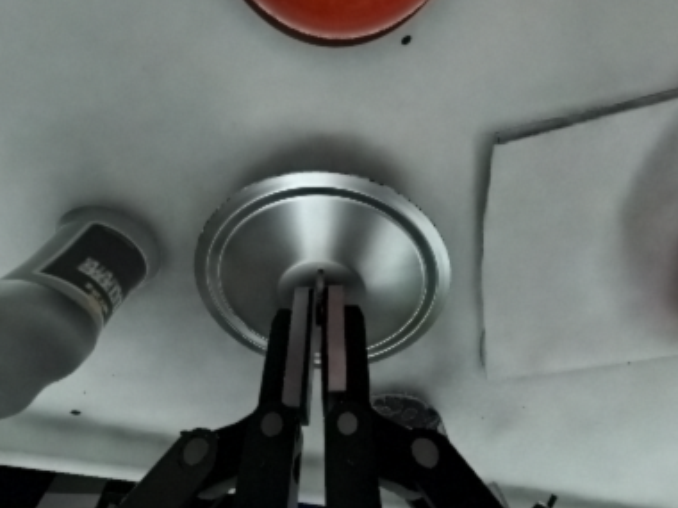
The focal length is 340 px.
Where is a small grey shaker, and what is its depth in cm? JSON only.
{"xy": [36, 346], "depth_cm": 9.9}
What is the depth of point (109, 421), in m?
0.226
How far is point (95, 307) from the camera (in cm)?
11.8
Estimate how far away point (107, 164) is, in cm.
13.2
